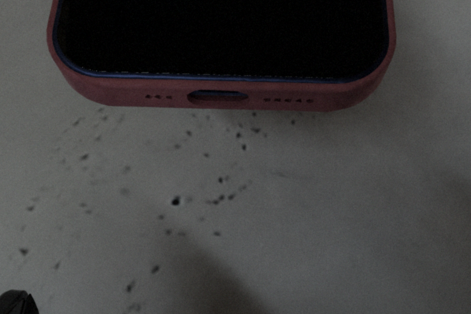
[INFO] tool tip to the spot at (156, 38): 0.060 meters
